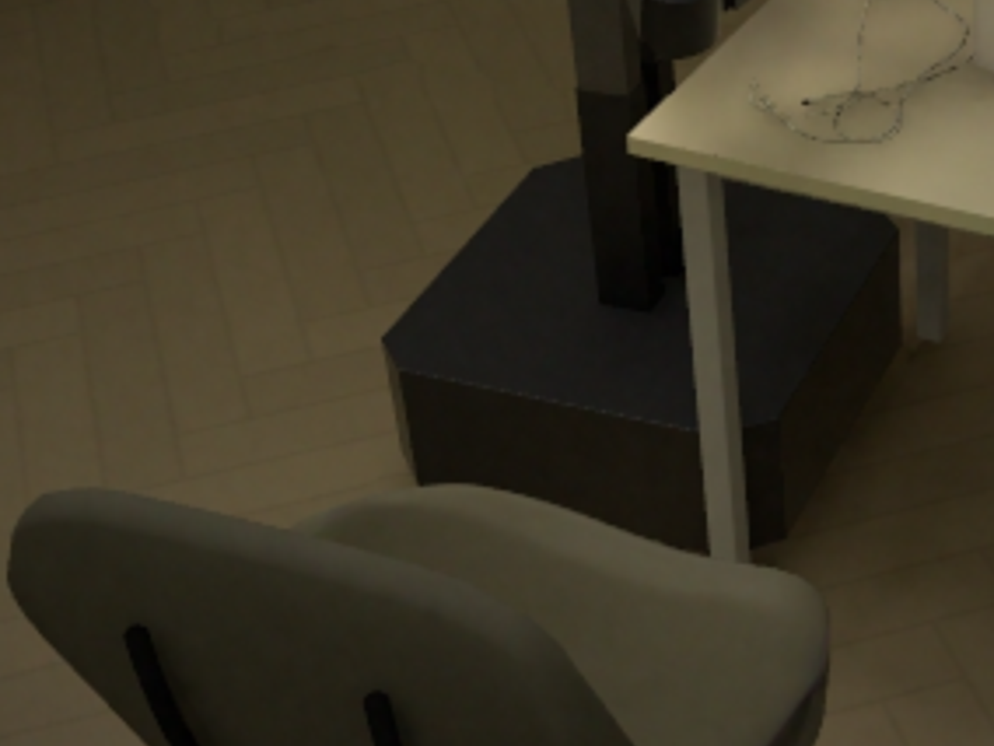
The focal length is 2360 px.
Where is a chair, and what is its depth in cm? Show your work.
Pixel: (656, 705)
Edge pixels: (77, 674), (828, 674)
Span in the image = 828 - 77 = 751 px
Real span ≈ 72.5 cm
Distance from the camera = focal length * real span / span in the image = 2360 * 72.5 / 751 = 227.8 cm
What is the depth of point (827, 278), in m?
3.380
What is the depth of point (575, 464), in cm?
323.3
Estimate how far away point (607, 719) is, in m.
1.926
